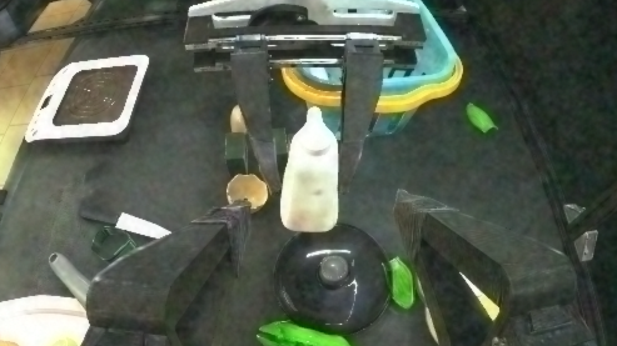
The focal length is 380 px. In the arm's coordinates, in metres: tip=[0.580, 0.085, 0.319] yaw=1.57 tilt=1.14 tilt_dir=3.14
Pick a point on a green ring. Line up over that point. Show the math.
Green ring: at (119, 252)
Where the gripper would land: (307, 319)
Error right in the picture ≈ -0.194 m
Error up in the picture ≈ 0.061 m
Picture right, in the arm's axes = (cos(yaw), sin(yaw)) = (cos(1.57), sin(1.57)) = (0.001, 1.000)
Picture up, in the arm's axes = (-sin(yaw), cos(yaw)) = (-1.000, 0.001)
Move = error right × picture right + error up × picture up = -0.194 × (0.001, 1.000) + 0.061 × (-1.000, 0.001) = (-0.061, -0.194) m
Target = tip + move = (0.580, 0.085) + (-0.061, -0.194) = (0.519, -0.109) m
Distance to move = √((-0.061)² + (-0.194)²) = 0.203 m
Lined up before moving (within 0.02 m)? 0.203 ≥ 0.02, so no
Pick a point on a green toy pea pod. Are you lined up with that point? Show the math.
Green toy pea pod: at (280, 331)
Where the gripper would land: (307, 319)
Error right in the picture ≈ -0.024 m
Error up in the picture ≈ -0.015 m
Picture right, in the arm's axes = (cos(yaw), sin(yaw)) = (cos(1.57), sin(1.57)) = (0.001, 1.000)
Picture up, in the arm's axes = (-sin(yaw), cos(yaw)) = (-1.000, 0.001)
Move = error right × picture right + error up × picture up = -0.024 × (0.001, 1.000) + (-0.015) × (-1.000, 0.001) = (0.015, -0.024) m
Target = tip + move = (0.580, 0.085) + (0.015, -0.024) = (0.595, 0.061) m
Distance to move = √(0.015² + (-0.024)²) = 0.028 m
Lined up (within 0.02 m)? 0.028 ≥ 0.02, so no
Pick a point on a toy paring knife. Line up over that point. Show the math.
Toy paring knife: at (123, 222)
Where the gripper would land: (307, 319)
Error right in the picture ≈ -0.203 m
Error up in the picture ≈ 0.102 m
Picture right, in the arm's axes = (cos(yaw), sin(yaw)) = (cos(1.57), sin(1.57)) = (0.001, 1.000)
Picture up, in the arm's axes = (-sin(yaw), cos(yaw)) = (-1.000, 0.001)
Move = error right × picture right + error up × picture up = -0.203 × (0.001, 1.000) + 0.102 × (-1.000, 0.001) = (-0.102, -0.203) m
Target = tip + move = (0.580, 0.085) + (-0.102, -0.203) = (0.478, -0.118) m
Distance to move = √((-0.102)² + (-0.203)²) = 0.227 m
Lined up before moving (within 0.02 m)? 0.227 ≥ 0.02, so no
